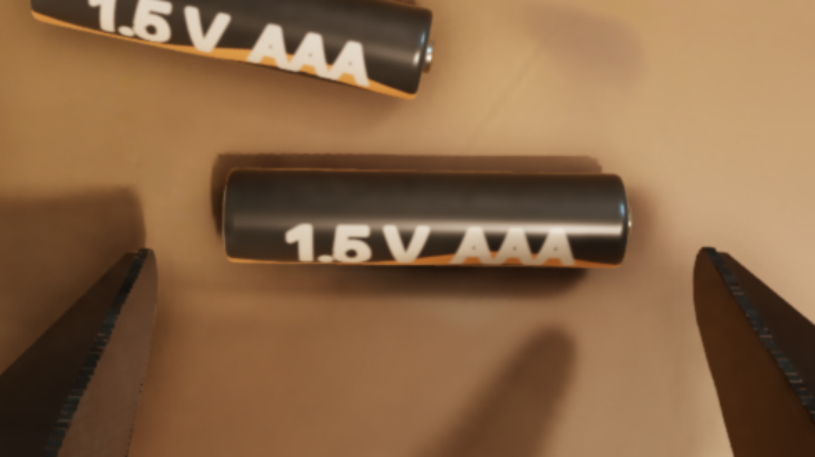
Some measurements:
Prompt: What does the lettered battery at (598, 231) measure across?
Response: 1.0 cm

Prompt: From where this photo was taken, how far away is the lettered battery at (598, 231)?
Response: 12.6 cm

